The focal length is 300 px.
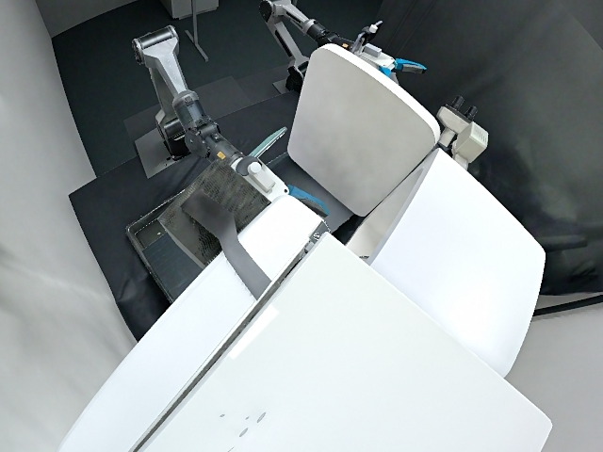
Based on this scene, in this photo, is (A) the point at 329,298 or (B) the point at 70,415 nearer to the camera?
(A) the point at 329,298

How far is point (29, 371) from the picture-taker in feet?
0.71

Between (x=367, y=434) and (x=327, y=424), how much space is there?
0.03 metres

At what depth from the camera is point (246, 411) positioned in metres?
0.16

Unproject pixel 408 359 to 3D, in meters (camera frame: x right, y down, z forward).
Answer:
(0.077, 0.096, 0.190)

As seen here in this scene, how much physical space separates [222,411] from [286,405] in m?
0.04

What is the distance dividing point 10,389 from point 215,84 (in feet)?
3.64

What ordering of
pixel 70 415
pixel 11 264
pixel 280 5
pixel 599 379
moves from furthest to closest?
pixel 280 5 > pixel 599 379 > pixel 11 264 > pixel 70 415

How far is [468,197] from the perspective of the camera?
1.224ft

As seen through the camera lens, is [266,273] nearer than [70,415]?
Yes

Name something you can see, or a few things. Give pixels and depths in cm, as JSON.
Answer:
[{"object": "white rounded appliance", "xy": [433, 256], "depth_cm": 33.1}]

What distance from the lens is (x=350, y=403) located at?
17.3 cm

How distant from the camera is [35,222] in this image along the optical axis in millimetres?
445

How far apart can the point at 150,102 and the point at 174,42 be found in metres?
1.54

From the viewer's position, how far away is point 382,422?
171 millimetres

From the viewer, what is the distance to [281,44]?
0.95m

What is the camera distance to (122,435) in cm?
13.5

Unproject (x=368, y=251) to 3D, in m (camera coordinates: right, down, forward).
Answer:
(0.159, 0.061, 0.690)
